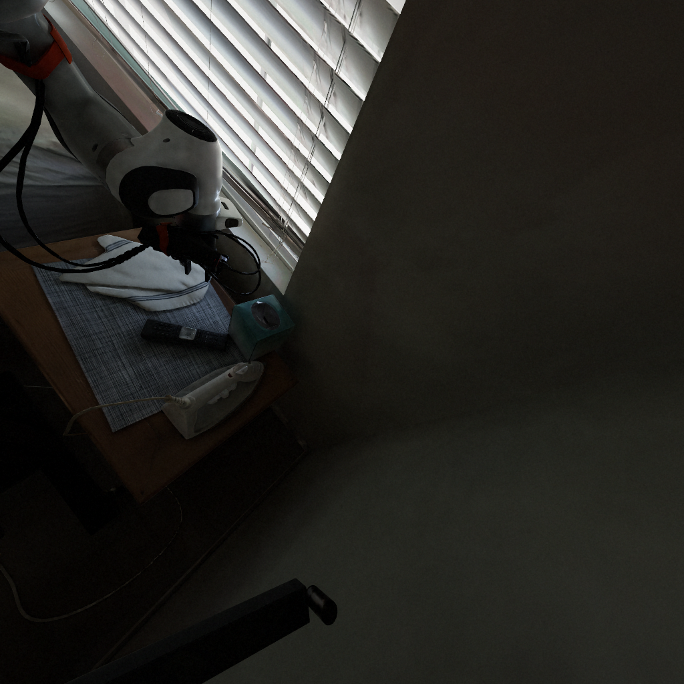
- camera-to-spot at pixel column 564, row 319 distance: 30.9 centimeters
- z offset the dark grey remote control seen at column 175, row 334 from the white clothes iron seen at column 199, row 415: 8.7 centimeters
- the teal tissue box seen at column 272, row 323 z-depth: 62.4 centimeters
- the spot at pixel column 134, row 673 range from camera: 12.5 centimeters
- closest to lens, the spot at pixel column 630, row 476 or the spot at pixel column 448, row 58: The spot at pixel column 630, row 476
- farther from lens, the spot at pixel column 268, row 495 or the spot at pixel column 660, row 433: The spot at pixel column 268, row 495
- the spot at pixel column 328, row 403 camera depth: 84.3 centimeters
